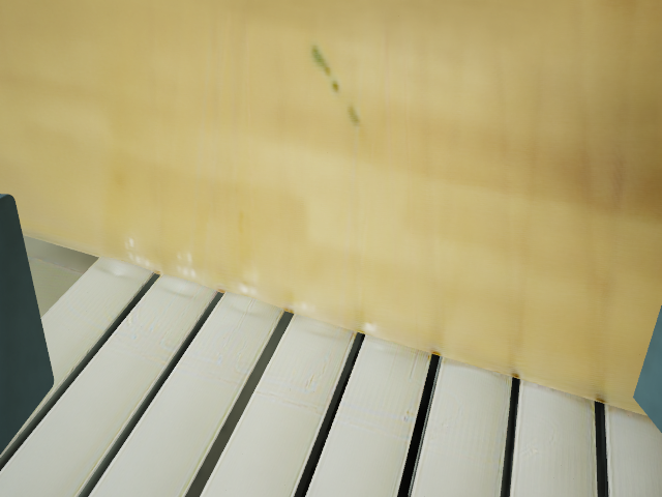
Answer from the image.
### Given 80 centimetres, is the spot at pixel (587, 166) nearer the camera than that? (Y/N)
Y

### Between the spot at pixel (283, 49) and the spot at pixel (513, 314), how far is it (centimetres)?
Around 28.2 centimetres

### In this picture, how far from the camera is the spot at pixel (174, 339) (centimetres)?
Around 51.9 centimetres

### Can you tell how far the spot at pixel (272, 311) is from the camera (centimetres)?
Around 54.7 centimetres

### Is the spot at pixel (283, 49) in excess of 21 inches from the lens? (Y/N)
N

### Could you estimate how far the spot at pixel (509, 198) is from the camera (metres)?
Around 0.378 metres

